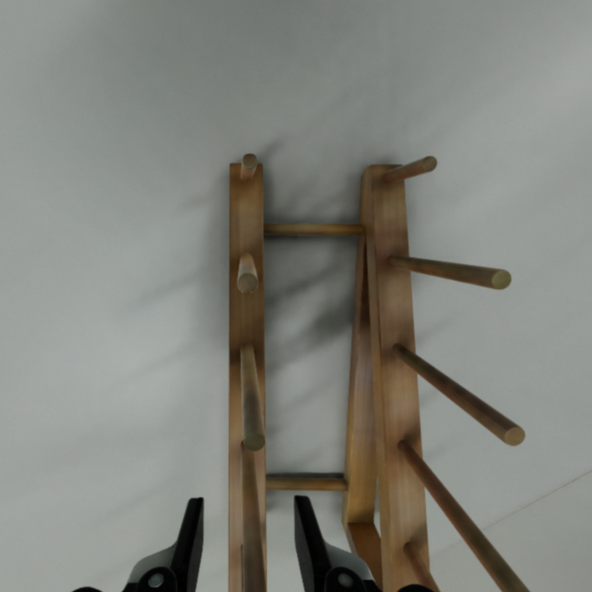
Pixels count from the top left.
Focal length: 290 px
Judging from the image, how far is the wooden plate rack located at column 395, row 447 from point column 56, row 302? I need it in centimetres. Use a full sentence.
The segment joining the wooden plate rack located at column 395, row 447 and point column 56, row 302 has a length of 26.6 centimetres.
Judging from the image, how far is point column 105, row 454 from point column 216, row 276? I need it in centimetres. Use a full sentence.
The segment joining point column 105, row 454 and point column 216, row 276 has a length of 18.7 centimetres.
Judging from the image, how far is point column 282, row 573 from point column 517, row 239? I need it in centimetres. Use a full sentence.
The segment joining point column 282, row 573 and point column 517, row 239 has a length of 35.9 centimetres.
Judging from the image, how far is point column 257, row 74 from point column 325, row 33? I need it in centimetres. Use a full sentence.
The segment joining point column 257, row 74 and point column 325, row 33 has a length of 5.4 centimetres.
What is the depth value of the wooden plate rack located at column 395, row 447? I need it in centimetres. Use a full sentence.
The z-distance from the camera to the wooden plate rack located at column 395, row 447 is 20.0 centimetres.
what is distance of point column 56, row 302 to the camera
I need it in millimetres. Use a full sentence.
From the lens, point column 56, row 302 is about 195 millimetres away.
